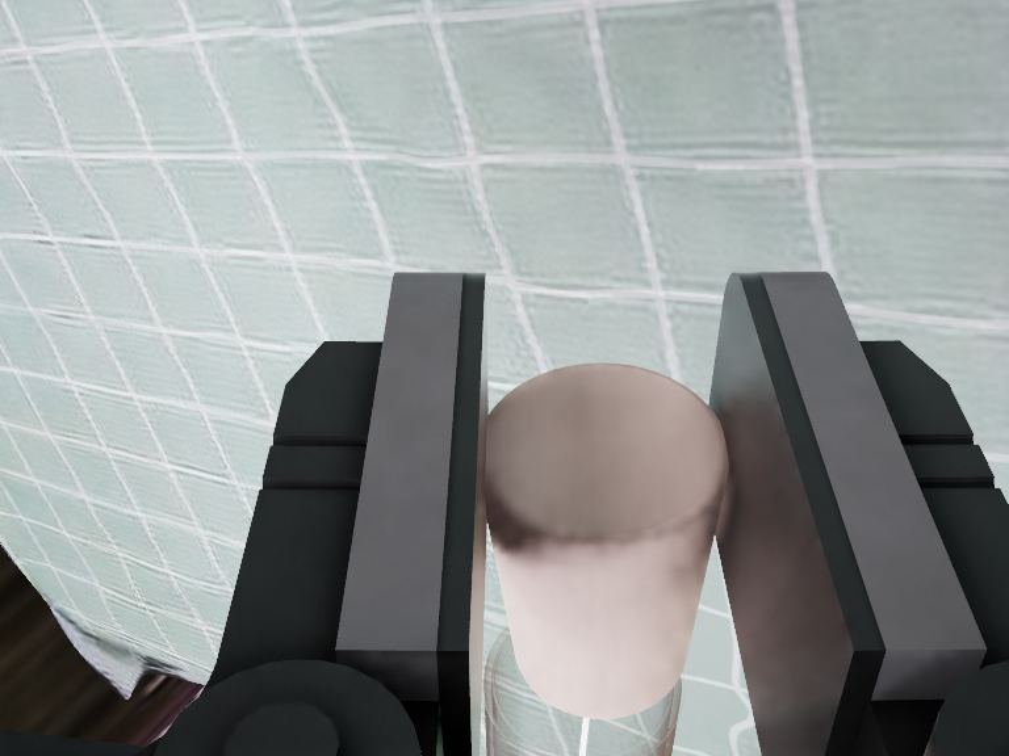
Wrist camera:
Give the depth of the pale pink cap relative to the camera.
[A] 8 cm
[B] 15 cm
A

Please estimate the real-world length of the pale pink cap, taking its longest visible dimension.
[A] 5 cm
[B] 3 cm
B

